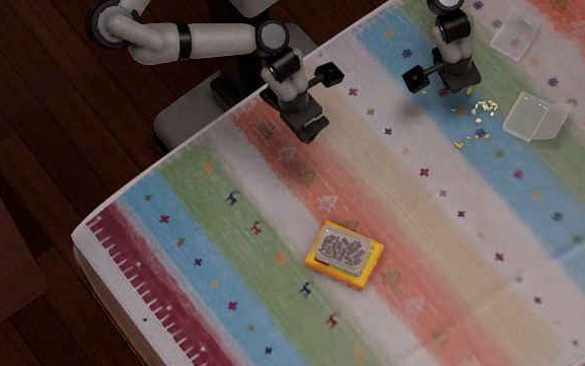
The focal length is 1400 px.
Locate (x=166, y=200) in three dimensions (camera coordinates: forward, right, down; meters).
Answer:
(2.847, -0.255, 0.035)

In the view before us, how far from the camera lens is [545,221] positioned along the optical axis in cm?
278.6

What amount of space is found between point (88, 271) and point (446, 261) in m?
0.709

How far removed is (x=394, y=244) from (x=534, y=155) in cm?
34.8

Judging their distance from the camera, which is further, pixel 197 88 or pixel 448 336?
pixel 197 88

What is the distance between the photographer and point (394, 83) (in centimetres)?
293.8

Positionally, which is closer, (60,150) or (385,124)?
(385,124)

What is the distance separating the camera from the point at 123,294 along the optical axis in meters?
2.762

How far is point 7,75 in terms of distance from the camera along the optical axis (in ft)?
12.686

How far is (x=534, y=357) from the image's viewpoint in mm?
2665

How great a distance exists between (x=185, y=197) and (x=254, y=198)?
142 mm

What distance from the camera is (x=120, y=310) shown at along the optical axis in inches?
108.20

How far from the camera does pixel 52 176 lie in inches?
146.64

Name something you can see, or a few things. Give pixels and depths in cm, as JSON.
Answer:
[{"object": "small clear box", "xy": [521, 23], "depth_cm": 294.4}, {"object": "translucent box", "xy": [528, 119], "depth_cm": 288.5}]

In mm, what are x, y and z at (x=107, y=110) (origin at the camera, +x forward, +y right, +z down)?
(3804, -500, -198)

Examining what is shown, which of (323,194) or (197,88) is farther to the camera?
(197,88)

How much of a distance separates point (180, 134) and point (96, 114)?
359 millimetres

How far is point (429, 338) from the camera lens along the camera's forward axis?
8.833 ft
